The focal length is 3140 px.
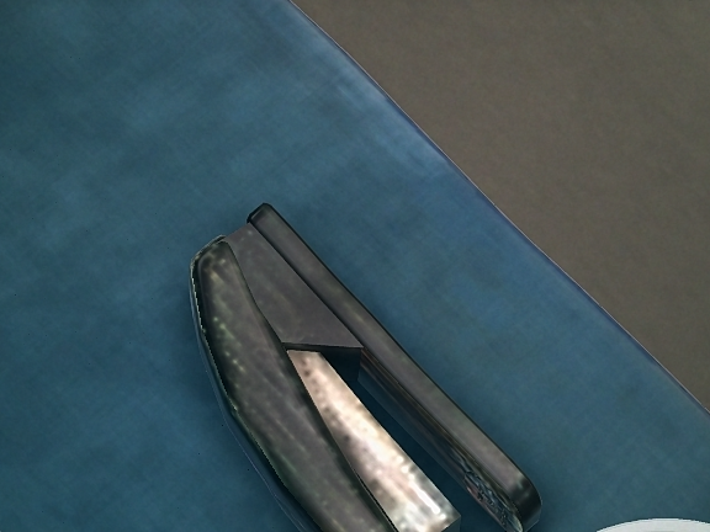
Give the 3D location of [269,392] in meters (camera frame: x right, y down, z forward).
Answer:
(-0.024, 0.036, 0.889)

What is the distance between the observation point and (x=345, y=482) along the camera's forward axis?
87.8 cm

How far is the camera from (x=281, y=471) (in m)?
0.88

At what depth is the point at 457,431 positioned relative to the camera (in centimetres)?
88.4

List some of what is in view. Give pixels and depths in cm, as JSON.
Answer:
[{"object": "black stapler", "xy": [281, 314], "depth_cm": 89.9}]

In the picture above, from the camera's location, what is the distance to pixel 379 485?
2.905 feet

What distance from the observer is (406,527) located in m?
0.88

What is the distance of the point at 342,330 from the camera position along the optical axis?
35.30 inches

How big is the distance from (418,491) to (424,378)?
0.106 ft

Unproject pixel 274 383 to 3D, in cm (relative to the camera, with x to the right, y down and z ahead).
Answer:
(-2.3, 3.3, 89.0)

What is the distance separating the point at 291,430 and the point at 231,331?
1.36 inches

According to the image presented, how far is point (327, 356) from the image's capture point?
2.961 ft

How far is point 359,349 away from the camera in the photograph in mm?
896
